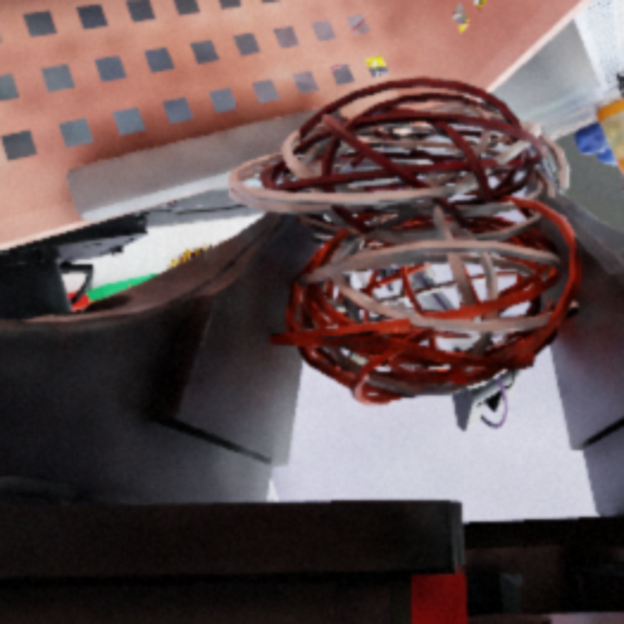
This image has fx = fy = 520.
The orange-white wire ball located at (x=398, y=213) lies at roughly 0.108 metres from the camera.
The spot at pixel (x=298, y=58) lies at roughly 0.192 metres from the camera.
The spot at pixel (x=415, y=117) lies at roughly 0.098 metres from the camera.
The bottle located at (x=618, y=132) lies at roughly 0.757 metres from the camera.
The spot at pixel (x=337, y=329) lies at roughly 0.101 metres from the camera.
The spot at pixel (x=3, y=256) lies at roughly 0.418 metres from the camera.
